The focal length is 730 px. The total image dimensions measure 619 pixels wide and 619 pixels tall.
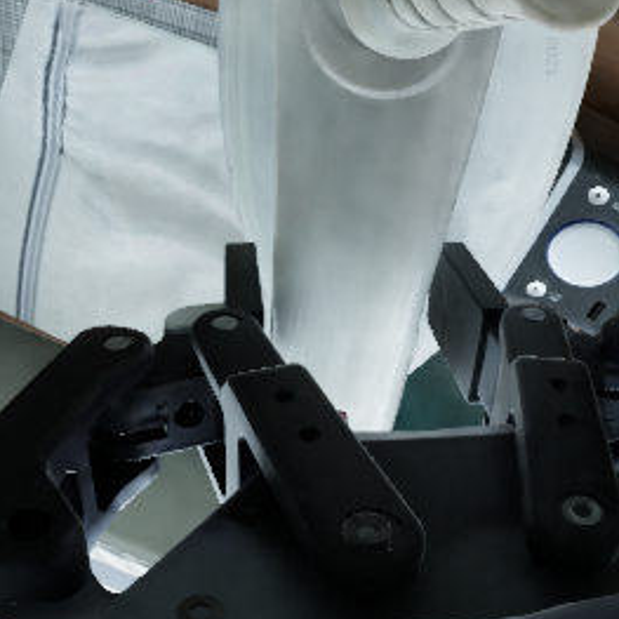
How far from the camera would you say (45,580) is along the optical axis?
74 millimetres

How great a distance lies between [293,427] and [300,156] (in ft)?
0.16

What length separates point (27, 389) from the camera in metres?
0.10

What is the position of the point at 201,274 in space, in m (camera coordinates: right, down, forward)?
(-0.077, -0.025, 0.511)

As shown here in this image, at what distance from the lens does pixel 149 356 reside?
0.380 feet

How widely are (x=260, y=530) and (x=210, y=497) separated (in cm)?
57.2

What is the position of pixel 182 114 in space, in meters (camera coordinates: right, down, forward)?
(-0.077, -0.120, 0.428)

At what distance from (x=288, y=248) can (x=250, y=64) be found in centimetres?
9.1

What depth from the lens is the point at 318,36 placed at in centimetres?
10.1

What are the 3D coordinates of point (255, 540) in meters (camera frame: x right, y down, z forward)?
(-0.006, 0.027, 0.082)

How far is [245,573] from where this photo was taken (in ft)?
0.25

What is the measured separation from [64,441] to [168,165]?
38.3 centimetres

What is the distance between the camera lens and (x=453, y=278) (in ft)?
0.51

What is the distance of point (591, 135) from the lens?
0.33 m

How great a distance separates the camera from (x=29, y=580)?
0.241ft

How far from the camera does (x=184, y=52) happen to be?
39.9cm
